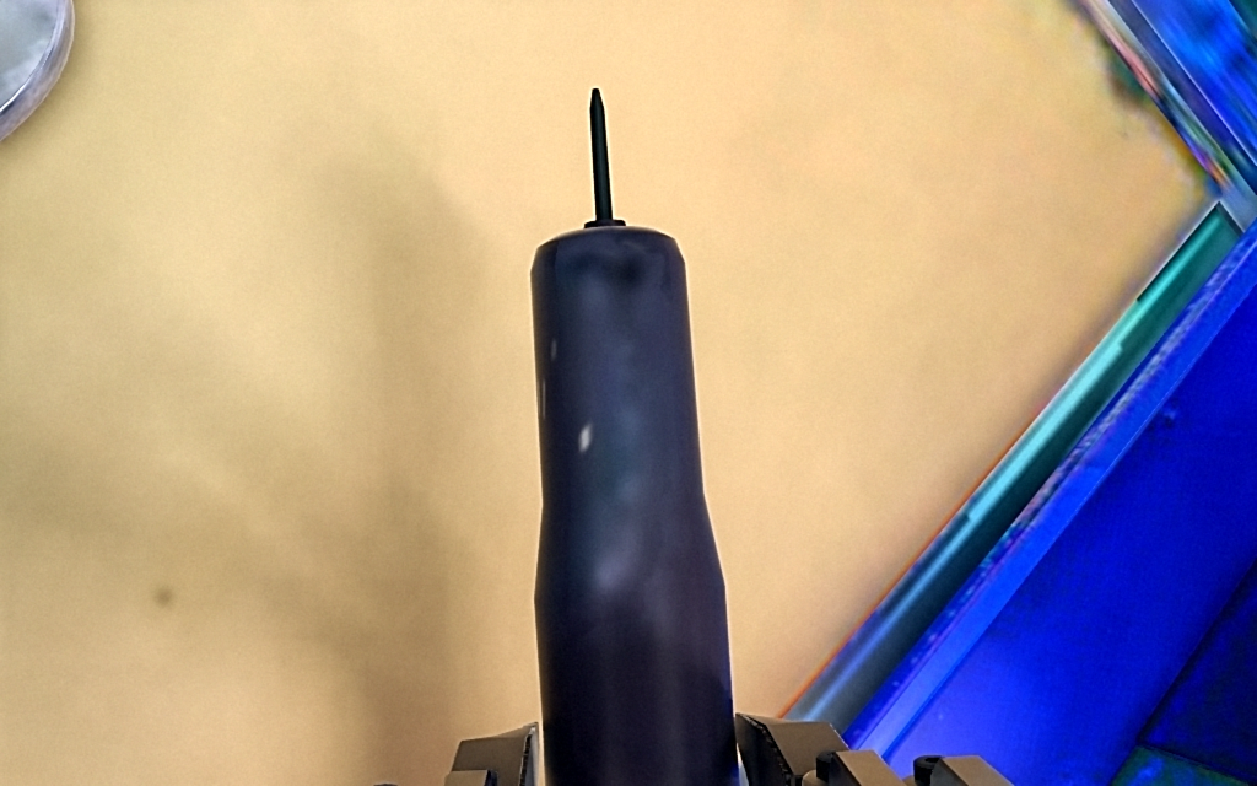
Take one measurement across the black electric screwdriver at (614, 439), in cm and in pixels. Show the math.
True size ≈ 3.0 cm
Endpoints: (539, 444), (699, 435)
Apparent size = √((699 − 539)² + (444 − 435)²) = 160 px
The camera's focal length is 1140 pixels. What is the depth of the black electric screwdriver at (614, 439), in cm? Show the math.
Distance from the camera = focal length × true size ÷ apparent size = 1140 × 3.0 ÷ 160 = 21.4 cm
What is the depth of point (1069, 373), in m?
0.33
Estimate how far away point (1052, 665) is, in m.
0.33
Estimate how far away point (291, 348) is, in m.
0.27
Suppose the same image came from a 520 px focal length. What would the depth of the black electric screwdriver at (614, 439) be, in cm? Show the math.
Distance from the camera = focal length × true size ÷ apparent size = 520 × 3.0 ÷ 160 = 9.8 cm
